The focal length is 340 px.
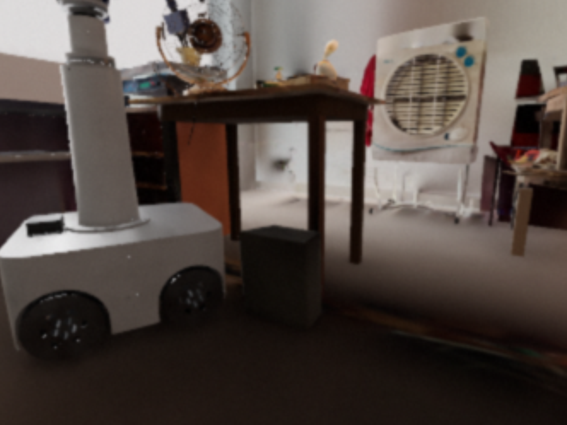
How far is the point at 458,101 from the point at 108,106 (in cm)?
199.9

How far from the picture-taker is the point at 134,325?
101.9 centimetres

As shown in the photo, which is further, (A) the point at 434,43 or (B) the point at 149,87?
(A) the point at 434,43

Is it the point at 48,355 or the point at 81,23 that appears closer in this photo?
the point at 48,355

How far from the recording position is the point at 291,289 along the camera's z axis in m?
1.068

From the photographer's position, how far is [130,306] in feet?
3.296

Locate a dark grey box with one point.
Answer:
(284, 272)

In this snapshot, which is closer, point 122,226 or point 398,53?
point 122,226

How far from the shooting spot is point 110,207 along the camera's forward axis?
3.614 feet

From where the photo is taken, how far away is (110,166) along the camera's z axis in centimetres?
108.4

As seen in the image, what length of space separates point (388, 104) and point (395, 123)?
15.1 cm

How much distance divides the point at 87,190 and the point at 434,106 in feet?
6.745

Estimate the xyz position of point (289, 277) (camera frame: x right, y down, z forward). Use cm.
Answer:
(2.5, 20.3, 105.9)

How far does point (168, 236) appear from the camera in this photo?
40.34 inches

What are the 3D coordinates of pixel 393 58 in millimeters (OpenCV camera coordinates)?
(774, -1063, 2288)

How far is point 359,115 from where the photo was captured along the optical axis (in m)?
1.411

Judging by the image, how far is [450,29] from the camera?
81.57 inches

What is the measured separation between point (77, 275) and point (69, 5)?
2.522ft

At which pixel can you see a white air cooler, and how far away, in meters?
(444,111), 2.243 meters
